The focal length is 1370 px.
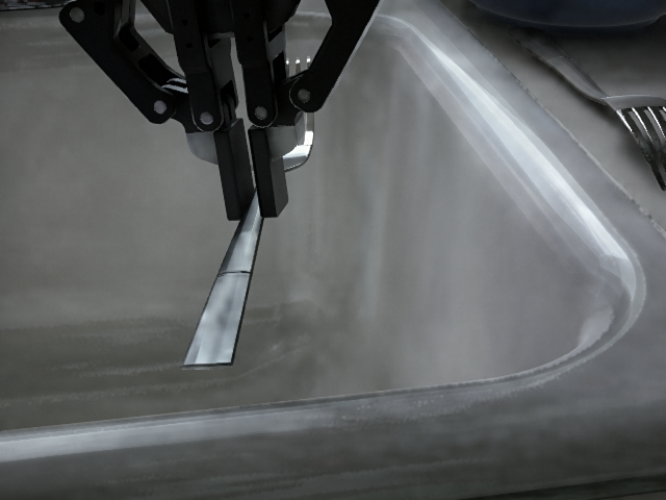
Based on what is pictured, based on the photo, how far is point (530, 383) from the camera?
15.13 inches

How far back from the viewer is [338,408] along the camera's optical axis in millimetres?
372

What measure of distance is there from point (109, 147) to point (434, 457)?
41.2cm

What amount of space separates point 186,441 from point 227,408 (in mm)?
19

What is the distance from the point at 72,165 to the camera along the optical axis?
73.1 centimetres

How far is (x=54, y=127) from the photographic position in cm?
72.2

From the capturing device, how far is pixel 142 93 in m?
0.540

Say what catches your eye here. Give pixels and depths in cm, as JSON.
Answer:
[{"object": "fork", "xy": [228, 288], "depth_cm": 51.6}]

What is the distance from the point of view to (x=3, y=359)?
748 mm

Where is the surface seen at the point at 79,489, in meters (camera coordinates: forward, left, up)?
(0.345, 0.064, -0.060)

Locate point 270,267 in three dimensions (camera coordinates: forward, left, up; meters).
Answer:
(0.774, 0.036, -0.010)

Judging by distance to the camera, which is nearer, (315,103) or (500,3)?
(315,103)

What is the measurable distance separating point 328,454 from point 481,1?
0.426 meters

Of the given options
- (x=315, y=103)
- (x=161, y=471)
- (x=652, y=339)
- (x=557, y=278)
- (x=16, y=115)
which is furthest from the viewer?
(x=16, y=115)

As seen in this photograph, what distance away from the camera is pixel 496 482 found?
363 millimetres

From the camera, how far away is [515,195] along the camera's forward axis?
0.528m

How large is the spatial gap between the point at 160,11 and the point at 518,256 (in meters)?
0.167

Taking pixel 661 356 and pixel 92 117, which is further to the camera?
pixel 92 117
